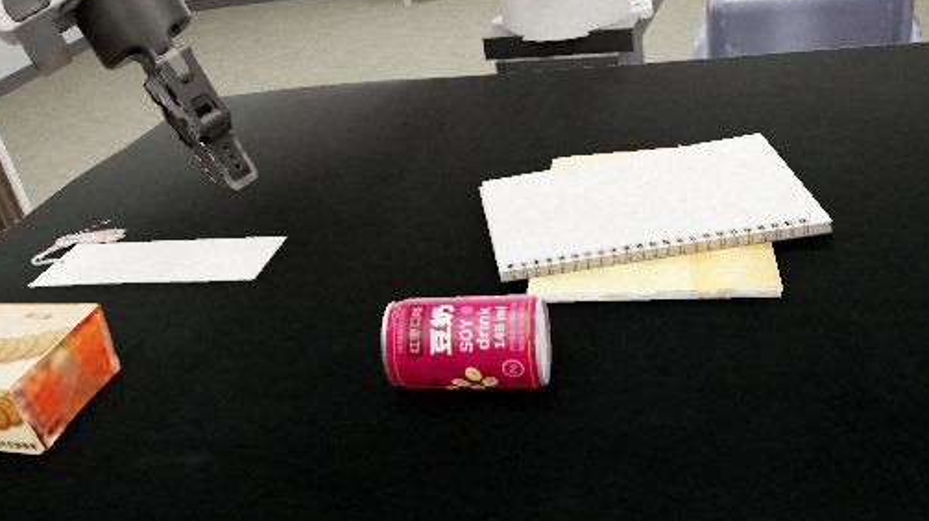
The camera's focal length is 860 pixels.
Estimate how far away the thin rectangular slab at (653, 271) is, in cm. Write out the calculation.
Actual size ≈ 13.2 cm
Opposite edges: (555, 274), (777, 269)
Size in pixels = √((777 - 555)² + (274 - 269)²) = 222 px
Depth = focal length × actual size / size in pixels = 860 × 13.2 / 222 = 51.1 cm
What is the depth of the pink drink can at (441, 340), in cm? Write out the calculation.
Actual size ≈ 9.7 cm
Opposite edges: (380, 340), (549, 340)
Size in pixels = 549 - 380 = 169 px
Depth = focal length × actual size / size in pixels = 860 × 9.7 / 169 = 49.4 cm
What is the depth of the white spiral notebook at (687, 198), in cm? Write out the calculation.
Actual size ≈ 21.1 cm
Opposite edges: (489, 229), (799, 182)
Size in pixels = √((799 - 489)² + (229 - 182)²) = 314 px
Depth = focal length × actual size / size in pixels = 860 × 21.1 / 314 = 57.8 cm
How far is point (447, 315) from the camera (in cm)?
47.2
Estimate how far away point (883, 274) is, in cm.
50.6
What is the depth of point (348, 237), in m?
0.690
